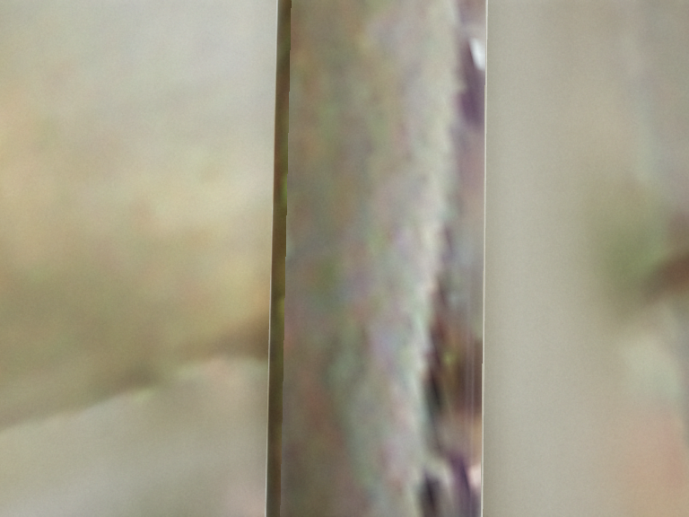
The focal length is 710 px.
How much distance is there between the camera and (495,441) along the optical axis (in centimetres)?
13.3

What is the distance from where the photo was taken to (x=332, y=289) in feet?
0.35

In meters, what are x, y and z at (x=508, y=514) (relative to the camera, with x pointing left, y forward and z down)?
(-0.030, 0.130, 0.047)

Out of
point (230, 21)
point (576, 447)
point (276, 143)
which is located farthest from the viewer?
point (230, 21)

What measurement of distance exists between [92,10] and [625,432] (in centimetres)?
14.0

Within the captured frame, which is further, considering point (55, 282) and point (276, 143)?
point (55, 282)

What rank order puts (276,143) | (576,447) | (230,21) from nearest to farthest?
(276,143) → (576,447) → (230,21)

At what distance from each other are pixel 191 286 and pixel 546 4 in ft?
0.31

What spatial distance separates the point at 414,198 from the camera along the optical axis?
4.21 inches

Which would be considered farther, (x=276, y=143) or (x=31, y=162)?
(x=31, y=162)

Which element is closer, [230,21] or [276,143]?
[276,143]

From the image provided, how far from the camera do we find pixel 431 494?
105 millimetres

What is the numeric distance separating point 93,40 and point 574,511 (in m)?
0.14

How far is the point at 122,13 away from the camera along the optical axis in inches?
6.05

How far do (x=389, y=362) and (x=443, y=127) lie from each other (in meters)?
0.04

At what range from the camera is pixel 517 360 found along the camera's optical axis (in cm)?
13.6

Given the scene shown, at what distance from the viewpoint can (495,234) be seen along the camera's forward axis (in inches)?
5.55

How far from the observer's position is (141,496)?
0.13 m

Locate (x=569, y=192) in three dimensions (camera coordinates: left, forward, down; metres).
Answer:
(-0.045, 0.142, -0.013)

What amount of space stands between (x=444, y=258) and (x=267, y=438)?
3.9 cm

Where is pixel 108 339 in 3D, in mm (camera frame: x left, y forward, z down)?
(47, 139, 16)

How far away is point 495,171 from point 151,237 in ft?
0.23

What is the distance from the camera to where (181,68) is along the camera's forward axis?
150 millimetres
